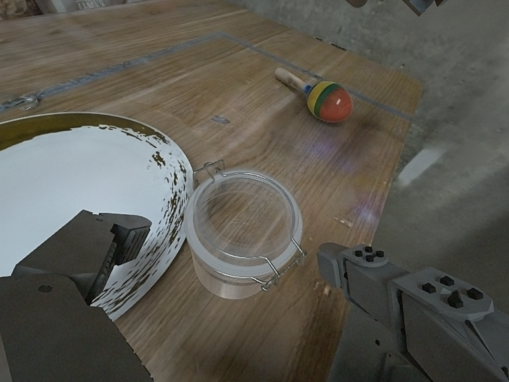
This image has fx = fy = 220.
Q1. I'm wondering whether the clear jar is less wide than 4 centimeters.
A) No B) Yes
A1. A) No

